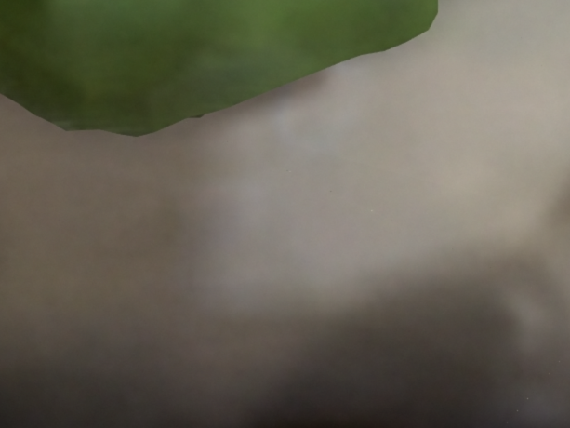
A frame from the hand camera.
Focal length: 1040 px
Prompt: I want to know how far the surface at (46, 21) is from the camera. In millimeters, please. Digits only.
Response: 82

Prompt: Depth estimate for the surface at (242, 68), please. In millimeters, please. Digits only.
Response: 82

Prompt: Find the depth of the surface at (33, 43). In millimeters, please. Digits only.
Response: 83

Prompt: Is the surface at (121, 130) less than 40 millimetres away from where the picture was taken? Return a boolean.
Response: False

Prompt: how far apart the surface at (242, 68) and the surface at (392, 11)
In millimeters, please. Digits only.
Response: 13

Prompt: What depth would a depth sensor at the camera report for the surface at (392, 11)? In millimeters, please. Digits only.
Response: 78

